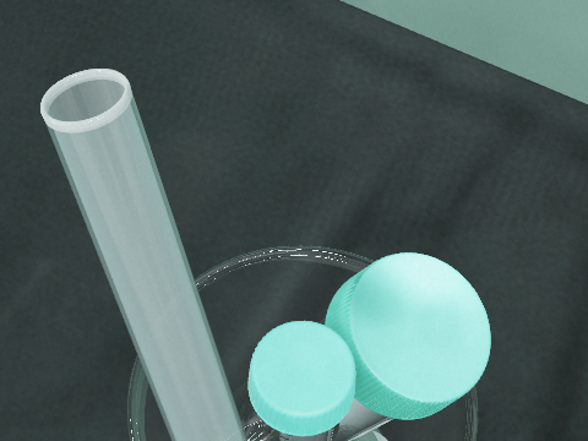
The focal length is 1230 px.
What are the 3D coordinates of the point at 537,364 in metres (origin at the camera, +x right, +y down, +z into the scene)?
(0.073, 0.043, 0.374)

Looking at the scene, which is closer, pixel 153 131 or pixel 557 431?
pixel 557 431

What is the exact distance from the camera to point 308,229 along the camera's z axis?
39.4cm

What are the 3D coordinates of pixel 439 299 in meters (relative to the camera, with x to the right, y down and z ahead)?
(0.031, 0.017, 0.260)

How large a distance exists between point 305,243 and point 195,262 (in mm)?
36

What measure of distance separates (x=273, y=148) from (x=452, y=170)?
0.059 metres

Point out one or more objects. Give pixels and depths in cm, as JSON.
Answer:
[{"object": "clear glass test tube", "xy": [195, 386], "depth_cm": 25.8}]

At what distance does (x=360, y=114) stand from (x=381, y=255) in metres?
0.054

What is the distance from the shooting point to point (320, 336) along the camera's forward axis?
0.245m

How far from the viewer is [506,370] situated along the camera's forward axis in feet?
1.222

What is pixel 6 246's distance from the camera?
0.387 meters

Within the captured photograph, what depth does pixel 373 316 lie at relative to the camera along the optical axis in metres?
0.253

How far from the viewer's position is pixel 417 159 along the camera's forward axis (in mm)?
407

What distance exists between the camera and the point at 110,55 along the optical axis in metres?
0.424

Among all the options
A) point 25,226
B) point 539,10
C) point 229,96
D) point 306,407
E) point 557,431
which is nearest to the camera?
point 306,407

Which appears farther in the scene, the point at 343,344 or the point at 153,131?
the point at 153,131

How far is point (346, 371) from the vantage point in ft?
0.791

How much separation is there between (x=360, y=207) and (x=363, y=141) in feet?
0.083
